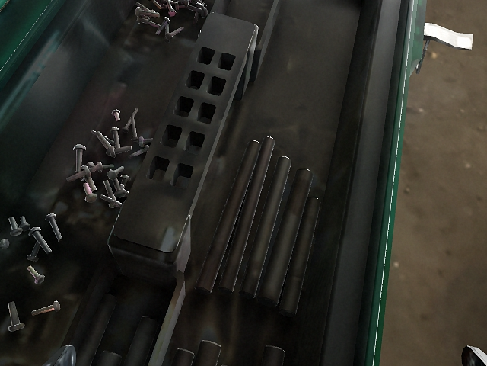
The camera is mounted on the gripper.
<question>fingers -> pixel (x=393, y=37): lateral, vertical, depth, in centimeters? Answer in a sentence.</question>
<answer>It needs 9.3 cm to the right, 6.0 cm up and 20.7 cm forward.</answer>
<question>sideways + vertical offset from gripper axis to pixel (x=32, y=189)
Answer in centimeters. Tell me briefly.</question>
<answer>It's 13.1 cm to the left and 1.9 cm down.</answer>
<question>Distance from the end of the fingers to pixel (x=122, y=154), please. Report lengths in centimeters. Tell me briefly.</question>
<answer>The fingertips are 18.1 cm from pixel (x=122, y=154).</answer>
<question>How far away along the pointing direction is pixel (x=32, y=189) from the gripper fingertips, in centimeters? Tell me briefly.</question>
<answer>About 13.7 cm along the axis.</answer>
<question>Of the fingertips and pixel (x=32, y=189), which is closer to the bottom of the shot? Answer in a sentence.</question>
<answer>The fingertips are closer to the bottom edge than pixel (x=32, y=189).</answer>
